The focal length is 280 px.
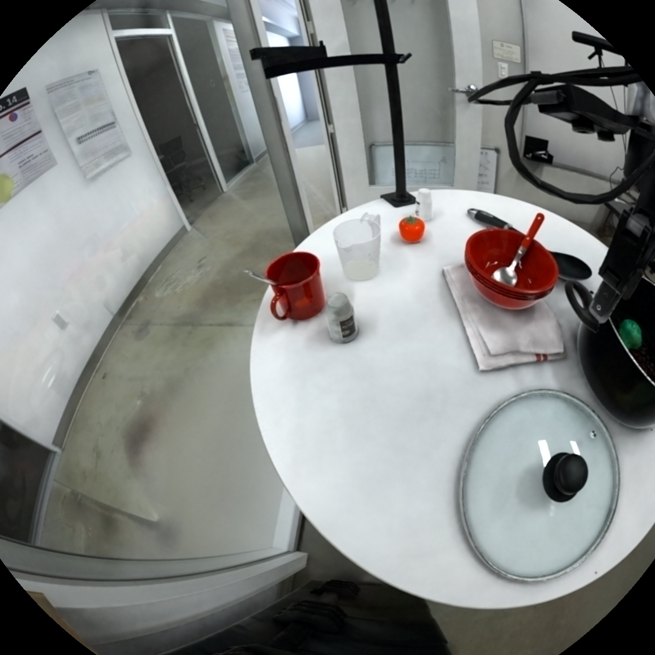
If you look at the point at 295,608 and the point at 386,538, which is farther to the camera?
the point at 295,608

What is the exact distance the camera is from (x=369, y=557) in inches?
8.60

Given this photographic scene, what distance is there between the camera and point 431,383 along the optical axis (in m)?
0.34

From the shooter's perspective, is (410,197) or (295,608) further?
(410,197)

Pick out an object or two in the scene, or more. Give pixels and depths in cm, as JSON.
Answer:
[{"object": "spoon", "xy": [510, 279], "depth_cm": 38.7}, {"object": "red mug", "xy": [297, 296], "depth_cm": 40.0}, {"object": "clear measuring cup", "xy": [360, 249], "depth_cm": 42.1}, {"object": "stacked red bowl", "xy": [500, 298], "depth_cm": 35.0}, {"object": "glass pot lid", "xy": [522, 504], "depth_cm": 19.5}, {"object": "white shaker", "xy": [423, 194], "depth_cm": 53.5}]

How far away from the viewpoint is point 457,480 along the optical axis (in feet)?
0.83

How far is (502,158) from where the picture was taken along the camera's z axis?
1399 millimetres

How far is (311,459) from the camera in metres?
0.30

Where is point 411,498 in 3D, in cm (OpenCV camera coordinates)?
(9.2, 18.7, 25.4)

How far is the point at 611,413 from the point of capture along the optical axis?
22.6cm

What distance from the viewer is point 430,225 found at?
56.6cm

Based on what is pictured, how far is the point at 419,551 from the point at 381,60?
811 mm

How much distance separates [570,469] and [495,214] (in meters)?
0.61

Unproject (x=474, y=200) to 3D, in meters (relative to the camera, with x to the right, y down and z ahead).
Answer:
(0.400, -0.344, 0.623)

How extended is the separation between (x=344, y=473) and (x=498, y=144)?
2.09 meters

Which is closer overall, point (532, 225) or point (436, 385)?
point (436, 385)

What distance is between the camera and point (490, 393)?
1.018 ft

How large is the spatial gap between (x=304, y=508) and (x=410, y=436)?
149 millimetres
